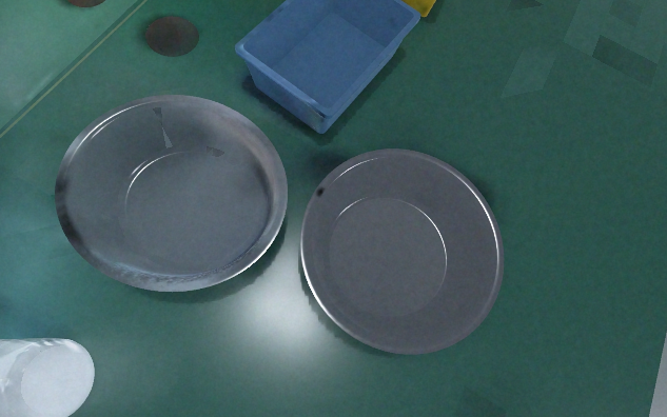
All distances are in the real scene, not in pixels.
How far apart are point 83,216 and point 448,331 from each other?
10.81 inches

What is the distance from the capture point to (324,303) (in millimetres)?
254

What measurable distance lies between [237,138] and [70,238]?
13.8 centimetres

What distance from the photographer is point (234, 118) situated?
0.289 m

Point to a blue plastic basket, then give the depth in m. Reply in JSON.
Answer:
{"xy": [331, 40], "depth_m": 0.385}

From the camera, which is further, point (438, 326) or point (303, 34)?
point (303, 34)

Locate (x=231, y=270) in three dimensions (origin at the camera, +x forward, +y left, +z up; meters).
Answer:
(0.252, 0.070, -0.043)

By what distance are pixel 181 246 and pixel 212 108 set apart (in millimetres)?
115

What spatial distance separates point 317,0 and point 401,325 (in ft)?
1.041

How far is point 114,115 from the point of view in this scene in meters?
0.278

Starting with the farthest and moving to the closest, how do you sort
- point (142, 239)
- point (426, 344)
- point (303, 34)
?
point (303, 34) → point (142, 239) → point (426, 344)

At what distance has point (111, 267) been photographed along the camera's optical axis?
0.244 metres

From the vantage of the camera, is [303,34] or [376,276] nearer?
[376,276]

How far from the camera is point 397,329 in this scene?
0.285 meters

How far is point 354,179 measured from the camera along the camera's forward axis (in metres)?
0.305

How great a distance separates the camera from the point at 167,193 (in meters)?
0.315

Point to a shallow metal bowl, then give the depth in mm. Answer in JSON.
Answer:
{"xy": [156, 181], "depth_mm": 317}

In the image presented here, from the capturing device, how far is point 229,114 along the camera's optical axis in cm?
28.9

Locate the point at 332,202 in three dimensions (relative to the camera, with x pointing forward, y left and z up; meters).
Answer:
(0.304, 0.001, 0.005)
